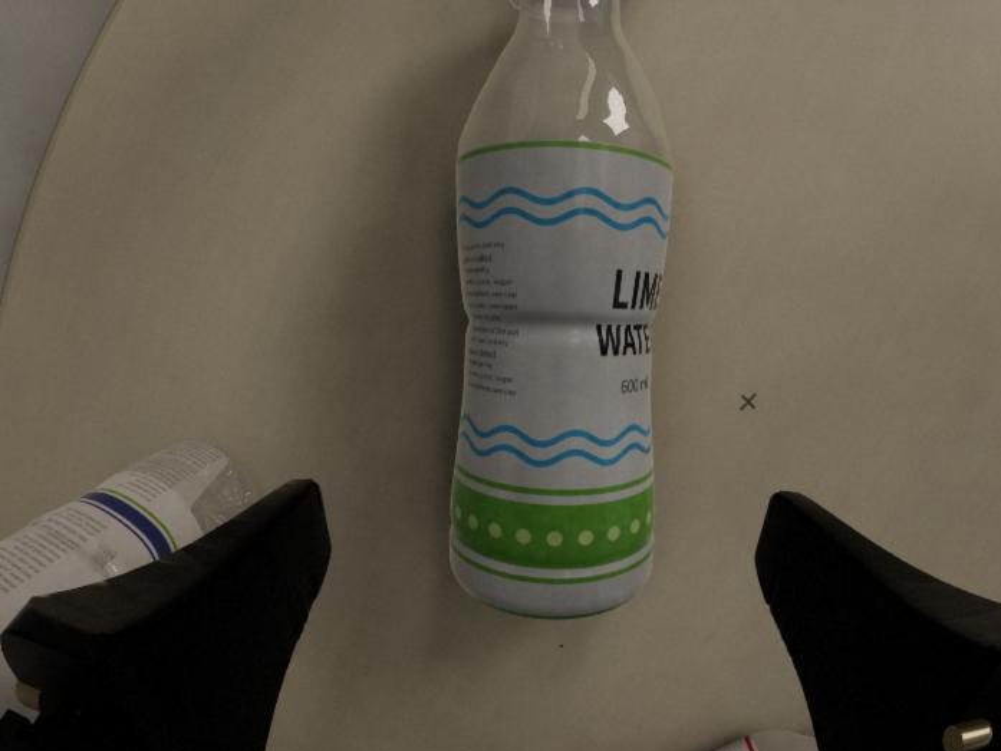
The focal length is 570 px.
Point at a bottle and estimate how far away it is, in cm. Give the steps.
Pixel: (543, 414)
Opposite edges: (464, 307), (656, 311)
Size in the image = sqrt((656 - 464)^2 + (311 - 307)^2) = 192 px
True size ≈ 5.7 cm
Depth = focal length * true size / size in the image = 570 * 5.7 / 192 = 16.9 cm
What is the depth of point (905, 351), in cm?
22.0
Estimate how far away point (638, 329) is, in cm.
16.6
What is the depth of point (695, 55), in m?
0.194
